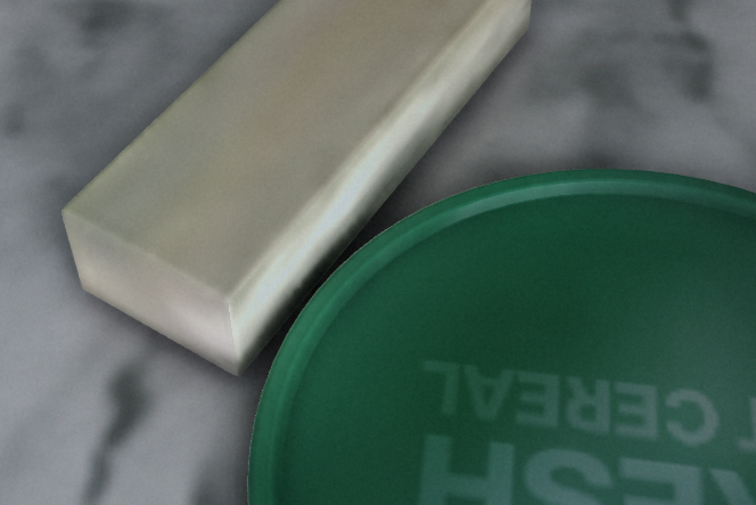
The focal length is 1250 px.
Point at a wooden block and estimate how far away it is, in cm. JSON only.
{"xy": [272, 180], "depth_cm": 14.8}
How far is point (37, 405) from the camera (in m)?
0.147
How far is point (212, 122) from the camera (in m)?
0.155
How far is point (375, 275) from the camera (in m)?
0.151
